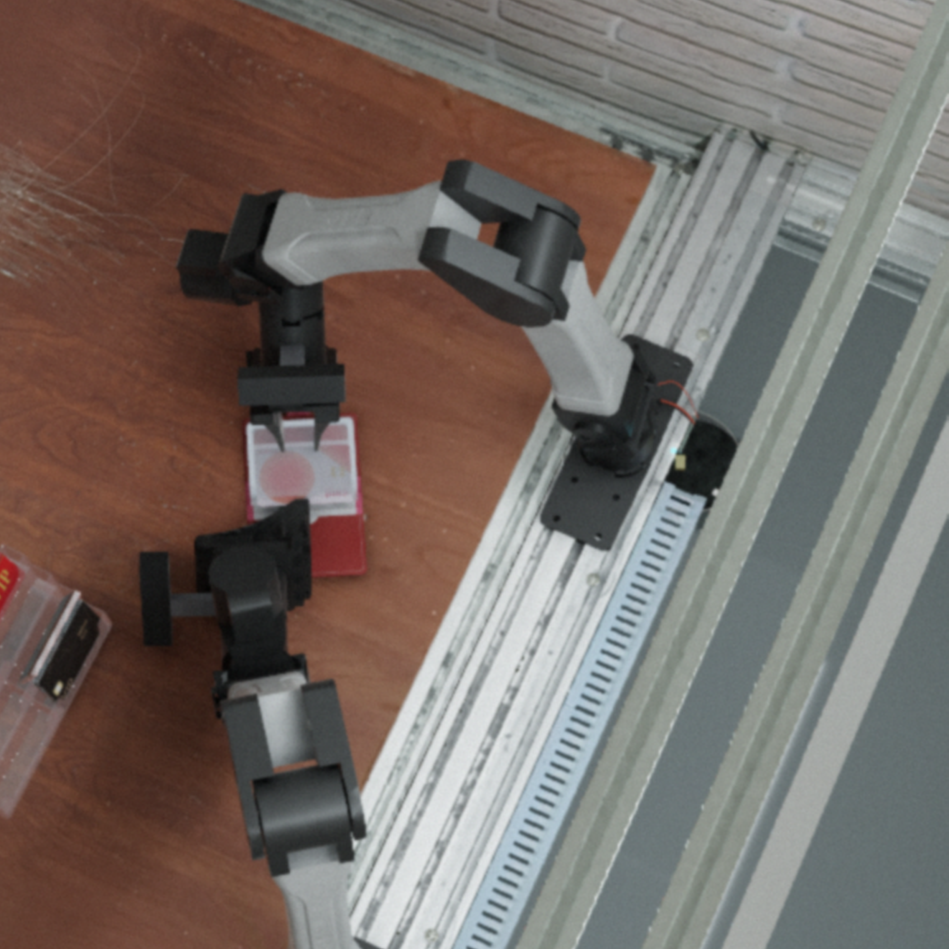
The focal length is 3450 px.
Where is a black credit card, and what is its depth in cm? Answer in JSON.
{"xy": [68, 649], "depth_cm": 302.9}
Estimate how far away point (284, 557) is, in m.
2.993
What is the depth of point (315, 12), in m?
3.323
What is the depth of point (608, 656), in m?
3.028
